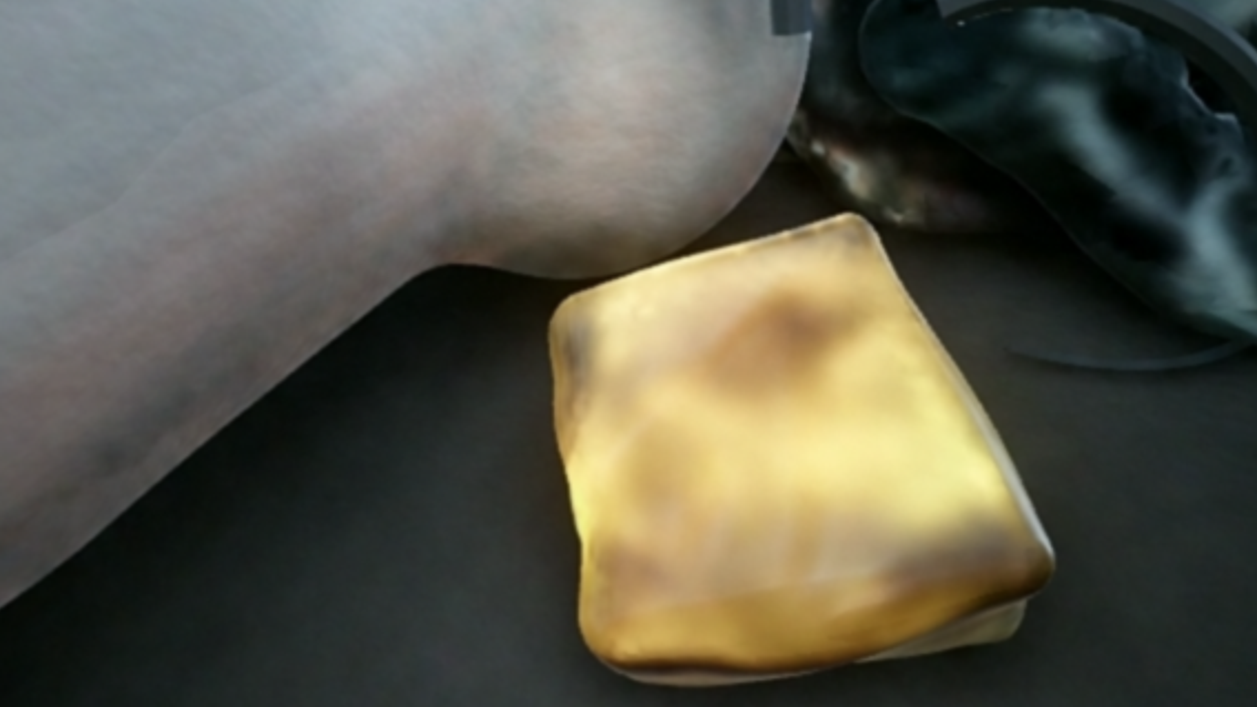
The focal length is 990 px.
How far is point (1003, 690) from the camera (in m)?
0.124
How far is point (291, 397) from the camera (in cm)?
19.5
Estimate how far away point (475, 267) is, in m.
0.226
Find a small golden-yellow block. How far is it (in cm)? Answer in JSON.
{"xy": [708, 484], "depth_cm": 11.6}
